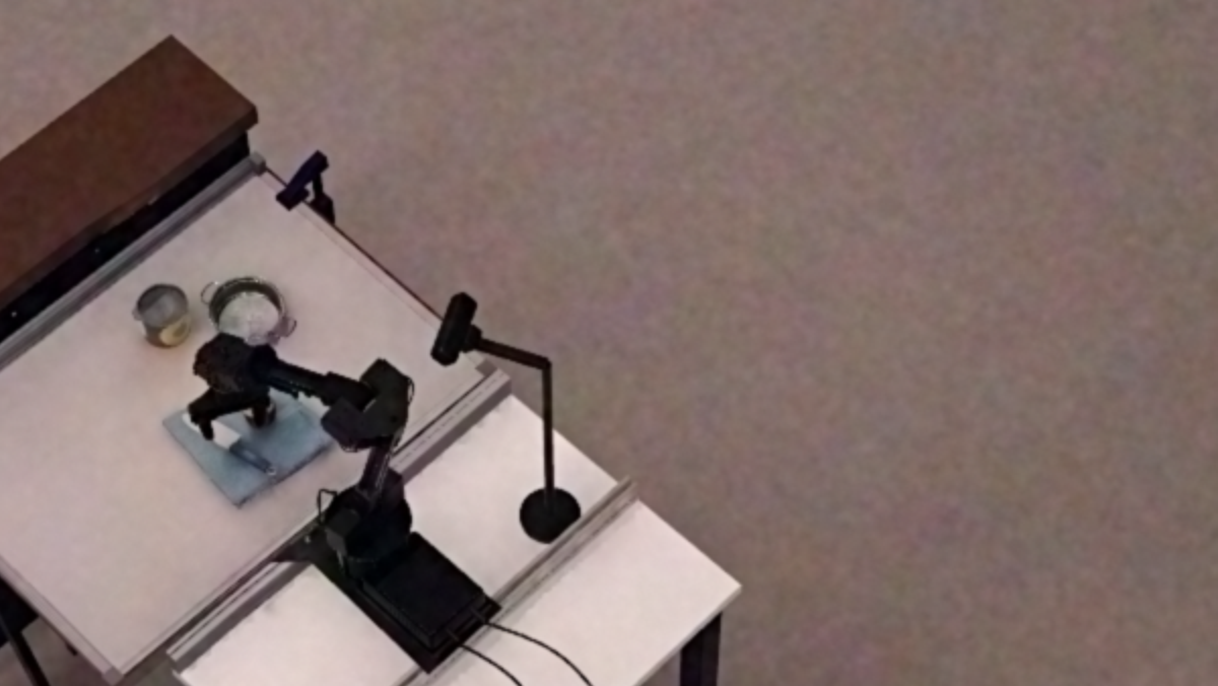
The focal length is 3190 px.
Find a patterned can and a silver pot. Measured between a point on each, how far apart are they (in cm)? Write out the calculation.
Patterned can: at (163, 309), depth ≈ 403.1 cm
Silver pot: at (234, 299), depth ≈ 409.0 cm
Gap in the image plane ≈ 8.7 cm
Depth gap = 409.0 − 403.1 = 5.9 cm
Straight-line distance = √(gap in the image plane² + depth gap²) = √(8.7² + 5.9²) = 10.5 cm
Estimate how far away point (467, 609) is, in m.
3.772
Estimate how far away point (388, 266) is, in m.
5.004
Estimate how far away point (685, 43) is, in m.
5.234
